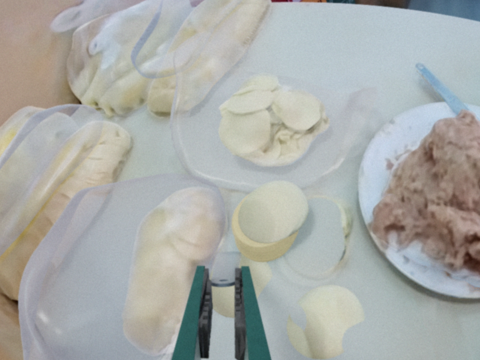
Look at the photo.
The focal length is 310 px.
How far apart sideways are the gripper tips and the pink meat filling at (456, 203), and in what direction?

Right: 19.4 cm.

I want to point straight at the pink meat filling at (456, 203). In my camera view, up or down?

Up.

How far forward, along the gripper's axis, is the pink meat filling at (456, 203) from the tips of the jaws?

Roughly 5.6 cm.

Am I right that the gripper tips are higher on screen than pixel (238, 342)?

Yes.

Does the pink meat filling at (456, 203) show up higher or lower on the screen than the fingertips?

Higher.

